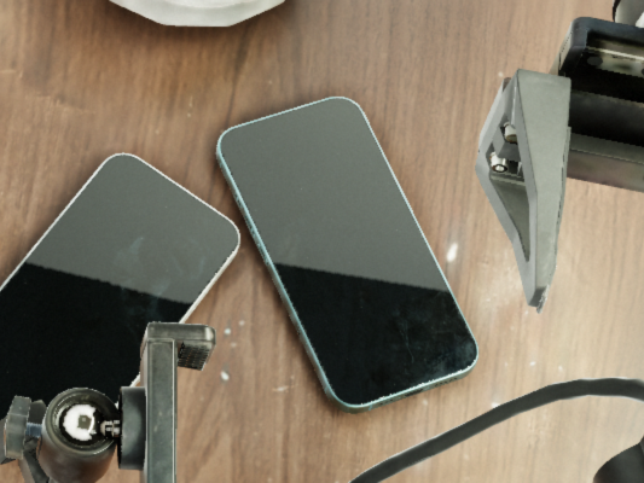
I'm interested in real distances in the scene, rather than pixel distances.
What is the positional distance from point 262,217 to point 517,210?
0.26m

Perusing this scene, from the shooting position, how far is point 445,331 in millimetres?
1303

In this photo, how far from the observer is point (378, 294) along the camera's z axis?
1.31 metres

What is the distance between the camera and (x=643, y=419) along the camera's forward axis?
4.310ft

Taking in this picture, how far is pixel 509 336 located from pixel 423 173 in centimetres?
8.8

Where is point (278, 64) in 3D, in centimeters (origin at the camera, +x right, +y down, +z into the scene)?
(-2.0, -8.1, 137.0)

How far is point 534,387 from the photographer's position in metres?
1.31

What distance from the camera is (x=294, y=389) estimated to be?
4.225ft

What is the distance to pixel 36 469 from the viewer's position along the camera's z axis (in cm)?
108.2

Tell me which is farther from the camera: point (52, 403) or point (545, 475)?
point (545, 475)

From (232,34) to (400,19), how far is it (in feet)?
0.27

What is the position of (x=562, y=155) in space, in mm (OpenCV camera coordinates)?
(84, -30, 1050)

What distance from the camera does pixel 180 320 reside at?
1.28 m

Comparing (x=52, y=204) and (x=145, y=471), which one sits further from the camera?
(x=52, y=204)

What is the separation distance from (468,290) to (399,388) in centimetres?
6.7

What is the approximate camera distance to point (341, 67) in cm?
137.6

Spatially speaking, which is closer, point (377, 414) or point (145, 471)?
point (145, 471)
